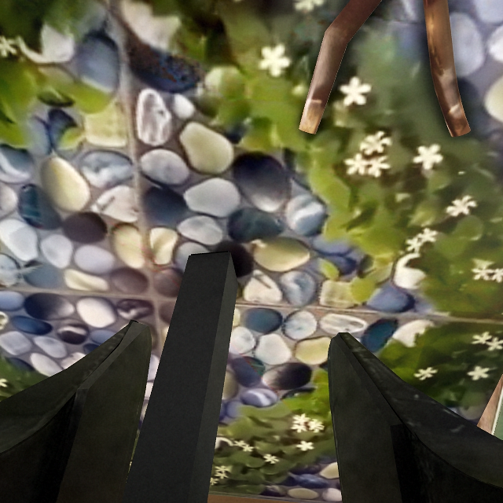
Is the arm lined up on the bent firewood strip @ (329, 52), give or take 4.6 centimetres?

nope

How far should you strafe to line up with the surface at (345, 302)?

right by 9.6 centimetres

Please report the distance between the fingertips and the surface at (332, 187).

about 33.1 centimetres

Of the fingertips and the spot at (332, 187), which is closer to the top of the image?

the spot at (332, 187)

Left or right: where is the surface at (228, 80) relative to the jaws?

left

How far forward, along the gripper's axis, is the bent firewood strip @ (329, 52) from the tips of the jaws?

about 28.3 centimetres

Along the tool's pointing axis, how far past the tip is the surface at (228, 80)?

about 28.9 centimetres

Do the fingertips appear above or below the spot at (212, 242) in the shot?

below

